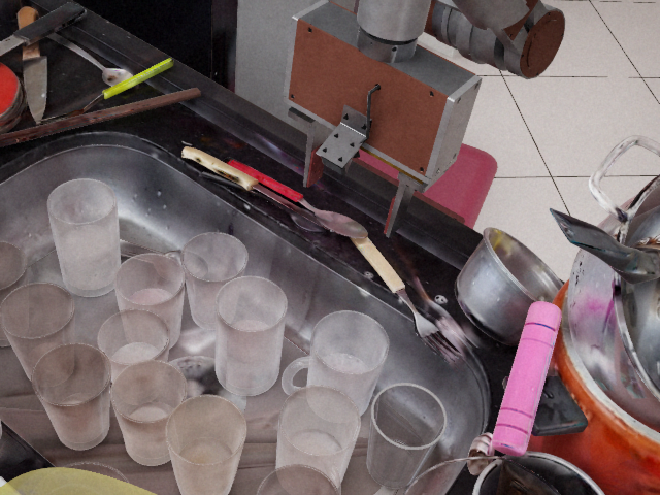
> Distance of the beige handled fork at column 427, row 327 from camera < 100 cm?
Yes
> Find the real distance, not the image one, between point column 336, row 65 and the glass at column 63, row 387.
~41.2 cm
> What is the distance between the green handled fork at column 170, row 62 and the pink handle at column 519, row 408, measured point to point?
~64.1 cm
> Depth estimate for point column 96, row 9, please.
~190.6 cm
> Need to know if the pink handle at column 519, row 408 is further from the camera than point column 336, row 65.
No
